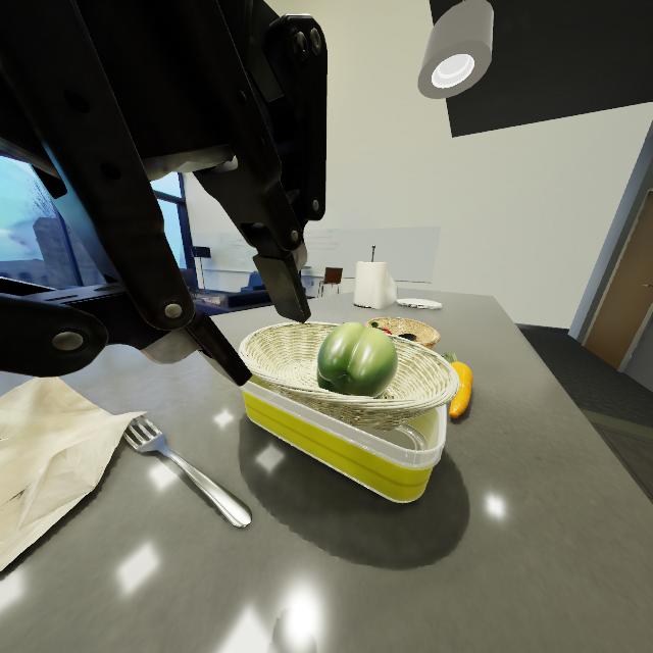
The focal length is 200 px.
[request] am i right that the white paper towel roll seen at (373,287) is further from camera than the silver utensil seen at (238,511)
(Y/N)
[reply] Y.
[request] How far is the surface at (511,387) from me, looking through this camera, in centimeters? No need to be exact. Answer in a sentence.
[reply] I'd estimate 36 cm.
[request] what depth is the green bell pepper seen at (365,351) at
(in centimeters) No need to be exact. Answer in a sentence.
[reply] I'd say 18 cm.
[request] Please compare the surface at (223,348) and the surface at (453,574) and say which is nearer to the camera. Answer in a sentence.
[reply] I'd say the surface at (223,348).
